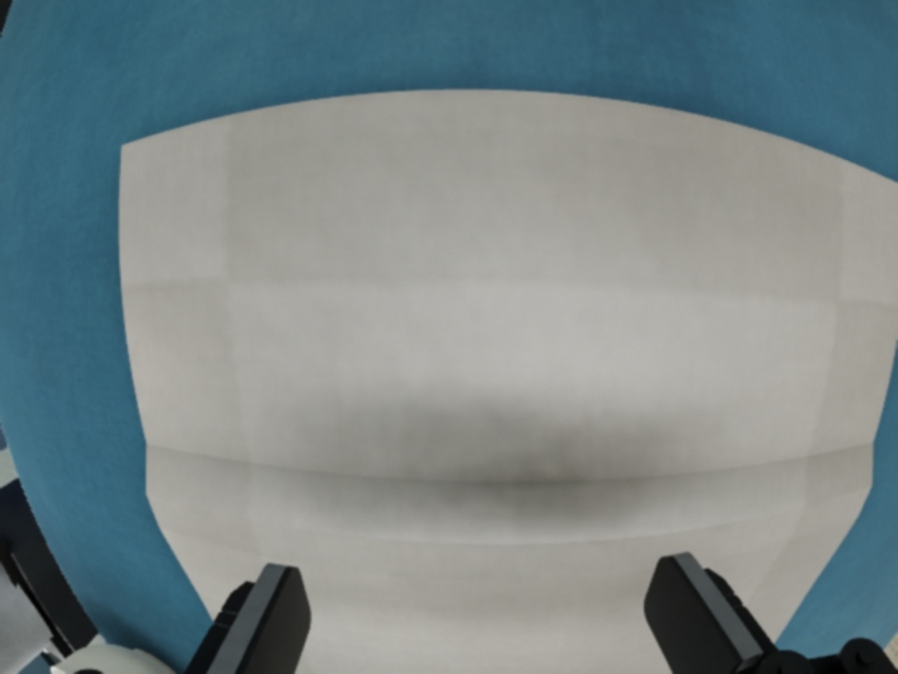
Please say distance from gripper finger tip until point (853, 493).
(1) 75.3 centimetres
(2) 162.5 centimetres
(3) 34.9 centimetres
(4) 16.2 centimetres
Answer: (4) 16.2 centimetres
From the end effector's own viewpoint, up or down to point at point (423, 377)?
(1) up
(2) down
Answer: (1) up
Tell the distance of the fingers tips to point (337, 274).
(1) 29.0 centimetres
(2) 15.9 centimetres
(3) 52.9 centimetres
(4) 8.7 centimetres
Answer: (4) 8.7 centimetres
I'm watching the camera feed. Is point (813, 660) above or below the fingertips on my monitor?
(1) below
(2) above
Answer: (1) below
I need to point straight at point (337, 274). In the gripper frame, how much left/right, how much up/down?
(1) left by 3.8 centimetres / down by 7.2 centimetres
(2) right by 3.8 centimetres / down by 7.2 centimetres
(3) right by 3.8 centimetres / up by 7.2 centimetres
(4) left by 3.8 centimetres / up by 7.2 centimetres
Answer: (4) left by 3.8 centimetres / up by 7.2 centimetres
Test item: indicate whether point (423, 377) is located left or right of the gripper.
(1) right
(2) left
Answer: (2) left
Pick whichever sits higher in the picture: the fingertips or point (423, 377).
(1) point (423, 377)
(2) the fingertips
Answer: (1) point (423, 377)
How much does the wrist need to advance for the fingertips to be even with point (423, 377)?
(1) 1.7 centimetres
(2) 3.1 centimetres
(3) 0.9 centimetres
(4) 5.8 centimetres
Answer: (2) 3.1 centimetres
